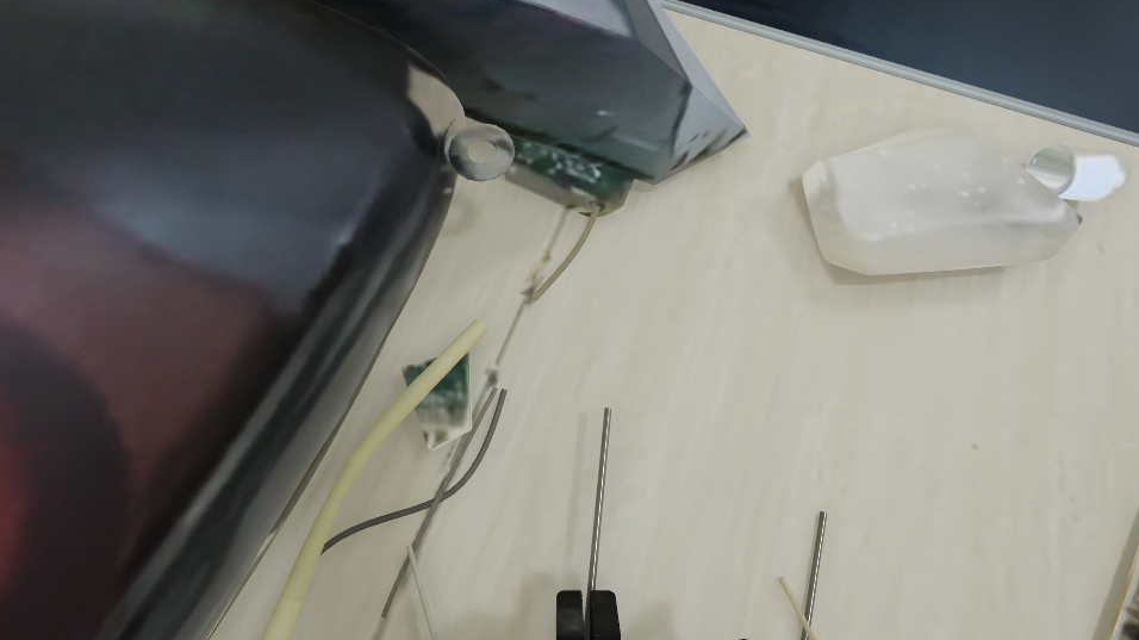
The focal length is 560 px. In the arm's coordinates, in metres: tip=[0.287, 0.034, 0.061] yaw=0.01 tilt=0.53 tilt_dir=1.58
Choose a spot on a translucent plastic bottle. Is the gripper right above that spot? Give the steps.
Translucent plastic bottle: pixel (897, 193)
Going straight down, the gripper lands at: (582, 598)
Error right in the picture ~ 0.137 m
Error up in the picture ~ 0.151 m
Picture right, in the arm's axes = (cos(yaw), sin(yaw)) = (cos(0.01), sin(0.01)) = (1.000, 0.010)
Picture up, in the arm's axes = (-sin(yaw), cos(yaw)) = (-0.010, 1.000)
Move = error right * picture right + error up * picture up = 0.137 * (1.000, 0.010) + 0.151 * (-0.010, 1.000) = (0.135, 0.152) m
Goal = tip + move = (0.287, 0.034) + (0.135, 0.152) = (0.422, 0.186) m
Distance to move = sqrt(0.135**2 + 0.152**2) = 0.203 m
Lined up (within 0.02 m)? 0.203 >= 0.02, so no
